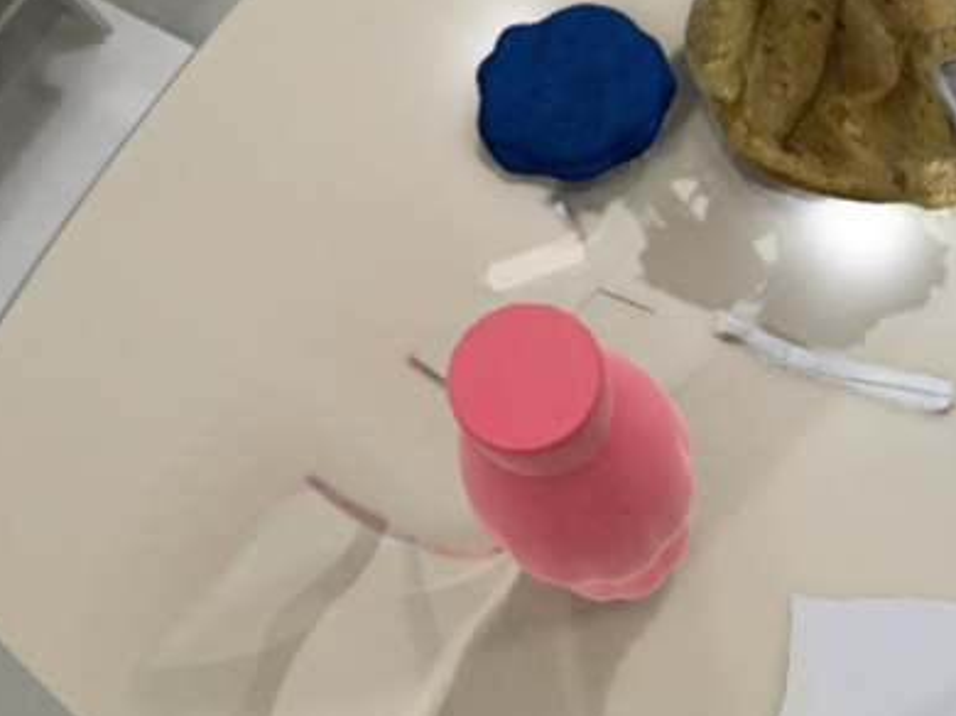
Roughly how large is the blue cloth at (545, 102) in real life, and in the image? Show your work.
Real size: about 12.2 cm
Edge pixels: (475, 125), (669, 64)
Size in the image = sqrt((669 - 475)^2 + (125 - 64)^2) = 203 px
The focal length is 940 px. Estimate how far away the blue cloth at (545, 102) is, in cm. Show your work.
Distance from the camera = focal length * real size / size in the image = 940 * 12.2 / 203 = 56.5 cm
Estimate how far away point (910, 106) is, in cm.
51.8
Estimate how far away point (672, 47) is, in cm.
56.4
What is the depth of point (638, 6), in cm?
57.7
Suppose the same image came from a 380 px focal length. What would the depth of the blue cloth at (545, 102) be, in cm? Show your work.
Distance from the camera = focal length * real size / size in the image = 380 * 12.2 / 203 = 22.8 cm
